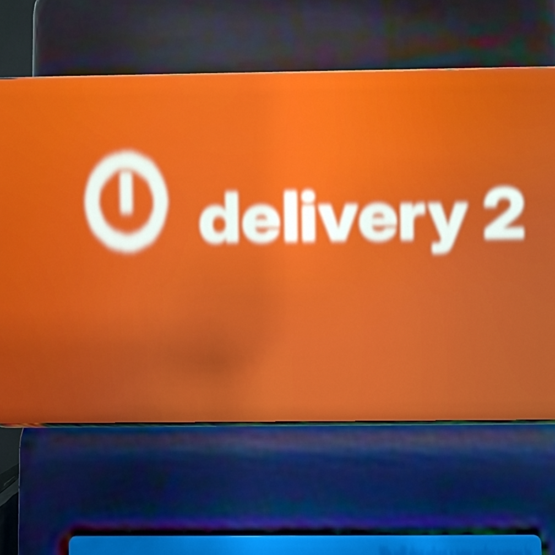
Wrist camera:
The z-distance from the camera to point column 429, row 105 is 2.5 inches.
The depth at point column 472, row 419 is 2.6 inches.
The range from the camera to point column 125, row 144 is 2.6 inches.
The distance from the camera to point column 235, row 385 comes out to 2.6 inches.
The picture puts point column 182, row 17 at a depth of 3.0 inches.
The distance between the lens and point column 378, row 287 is 2.6 inches.
